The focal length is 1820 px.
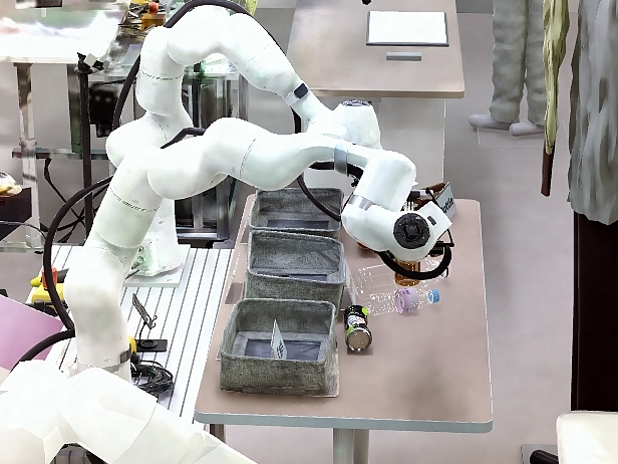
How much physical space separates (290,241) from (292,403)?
0.659 metres

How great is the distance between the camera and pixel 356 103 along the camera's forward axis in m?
4.295

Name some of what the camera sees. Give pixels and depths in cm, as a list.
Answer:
- can sign [278, 343]: 382.8 cm
- clear plastic bottle [403, 304]: 406.2 cm
- small can [354, 316]: 395.5 cm
- phone stand [152, 343]: 424.7 cm
- grey fabric basket [300, 332]: 396.3 cm

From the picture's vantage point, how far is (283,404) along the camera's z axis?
12.109 feet

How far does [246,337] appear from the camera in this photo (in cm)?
394.9

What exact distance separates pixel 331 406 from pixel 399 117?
8.442 feet

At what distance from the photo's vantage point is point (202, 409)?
3671 mm

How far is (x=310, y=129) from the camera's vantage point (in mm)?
4314

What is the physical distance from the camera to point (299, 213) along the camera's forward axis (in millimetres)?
4607

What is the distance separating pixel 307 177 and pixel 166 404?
2.333 metres

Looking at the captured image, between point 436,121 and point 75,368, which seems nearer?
point 75,368

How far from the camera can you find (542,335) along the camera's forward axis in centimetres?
594.4

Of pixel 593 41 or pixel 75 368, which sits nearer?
pixel 75 368

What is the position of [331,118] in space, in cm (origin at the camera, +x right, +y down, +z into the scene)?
(5.3, -27.0, 430.7)

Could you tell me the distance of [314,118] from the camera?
4.412 metres

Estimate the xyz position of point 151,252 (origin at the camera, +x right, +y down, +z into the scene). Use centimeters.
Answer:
(-39.5, 5.2, 456.8)

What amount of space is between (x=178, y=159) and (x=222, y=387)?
52.1 cm

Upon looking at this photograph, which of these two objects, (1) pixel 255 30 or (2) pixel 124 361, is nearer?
(2) pixel 124 361
